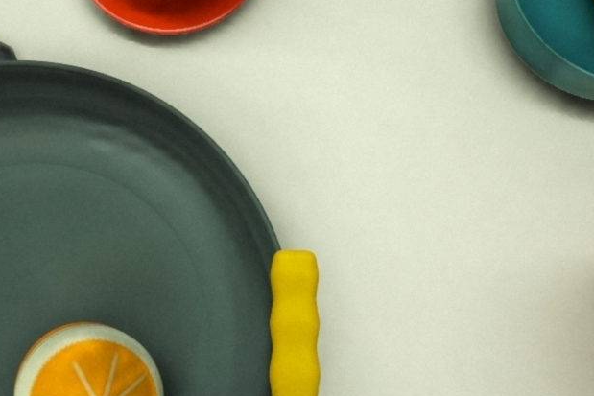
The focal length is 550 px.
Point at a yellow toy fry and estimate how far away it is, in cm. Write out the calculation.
Position in the image: (293, 319)
Edges: (270, 364), (319, 364)
Span in the image = 319 - 270 = 49 px
Actual span ≈ 1.2 cm
Depth = focal length × actual span / span in the image = 550 × 1.2 / 49 = 13.5 cm
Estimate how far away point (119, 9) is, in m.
0.278
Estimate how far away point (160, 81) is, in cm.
28.0
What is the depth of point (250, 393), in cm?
23.5
